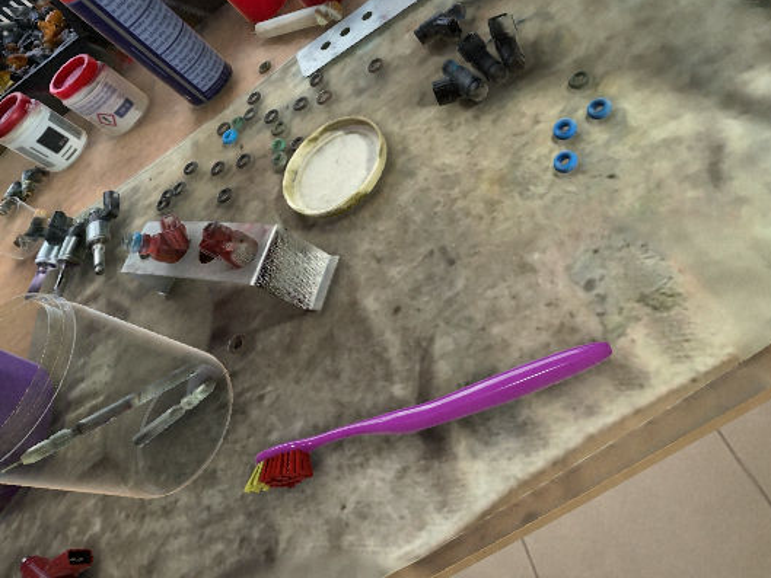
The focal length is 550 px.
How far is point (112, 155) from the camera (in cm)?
55.3
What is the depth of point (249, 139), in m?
0.46
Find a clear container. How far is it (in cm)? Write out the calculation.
Pixel: (98, 420)
Opposite edges: (102, 493), (120, 320)
Span in pixels = √((120 − 102)² + (493 − 320)²) = 174 px
Physical span ≈ 8.7 cm
Depth = focal length × physical span ÷ span in pixels = 550 × 8.7 ÷ 174 = 27.5 cm
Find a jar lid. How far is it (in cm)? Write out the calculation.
Pixel: (314, 188)
Opposite edges: (293, 209), (376, 126)
Span in pixels = √((376 − 293)² + (209 − 126)²) = 117 px
Physical span ≈ 8.2 cm
Depth = focal length × physical span ÷ span in pixels = 550 × 8.2 ÷ 117 = 38.5 cm
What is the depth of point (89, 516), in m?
0.34
